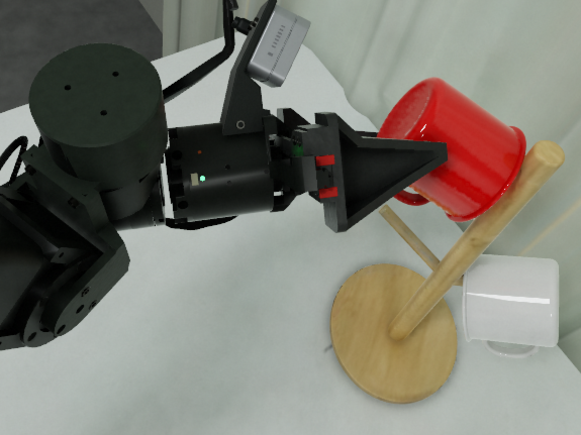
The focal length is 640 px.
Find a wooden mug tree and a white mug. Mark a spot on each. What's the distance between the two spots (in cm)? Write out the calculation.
Wooden mug tree: at (394, 351), depth ~ 61.0 cm
White mug: at (489, 292), depth ~ 48.9 cm
Offset across the image ~ 9.6 cm
Depth offset = 61.0 - 48.9 = 12.1 cm
Total distance = sqrt(offset across the image**2 + depth offset**2) = sqrt(9.6**2 + 12.1**2) = 15.4 cm
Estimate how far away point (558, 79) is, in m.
0.536
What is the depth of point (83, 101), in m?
0.303
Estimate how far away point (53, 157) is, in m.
0.317
